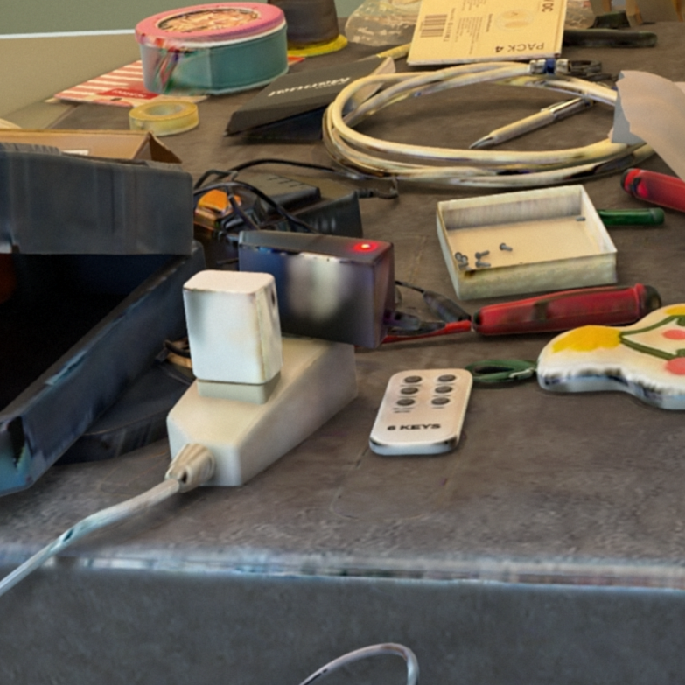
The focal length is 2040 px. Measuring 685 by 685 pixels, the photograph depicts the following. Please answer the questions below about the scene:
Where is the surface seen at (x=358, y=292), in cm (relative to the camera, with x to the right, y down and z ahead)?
(0.7, -2.1, 88.1)

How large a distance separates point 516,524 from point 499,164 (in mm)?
485

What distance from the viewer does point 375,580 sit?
0.774 meters

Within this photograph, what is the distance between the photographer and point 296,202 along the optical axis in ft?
3.629

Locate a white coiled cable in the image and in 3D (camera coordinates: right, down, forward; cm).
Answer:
[523, 168], at (10.5, -10.1, 118.6)

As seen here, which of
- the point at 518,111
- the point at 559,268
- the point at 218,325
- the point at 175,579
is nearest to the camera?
the point at 175,579

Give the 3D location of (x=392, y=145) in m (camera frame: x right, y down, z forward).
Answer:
(0.030, -0.117, 1.218)

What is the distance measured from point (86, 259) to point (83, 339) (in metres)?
0.138

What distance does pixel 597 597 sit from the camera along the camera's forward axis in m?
0.752

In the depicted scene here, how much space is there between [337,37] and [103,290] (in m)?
0.588

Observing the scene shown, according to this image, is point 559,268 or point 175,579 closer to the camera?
point 175,579

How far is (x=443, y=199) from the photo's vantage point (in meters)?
1.185

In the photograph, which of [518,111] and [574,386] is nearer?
[574,386]

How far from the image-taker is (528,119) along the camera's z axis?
1.296 meters

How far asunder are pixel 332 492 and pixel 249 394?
59 mm

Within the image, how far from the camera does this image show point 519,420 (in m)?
0.881

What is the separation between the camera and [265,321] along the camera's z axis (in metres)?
0.852

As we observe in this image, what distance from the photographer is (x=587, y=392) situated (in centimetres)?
90.2
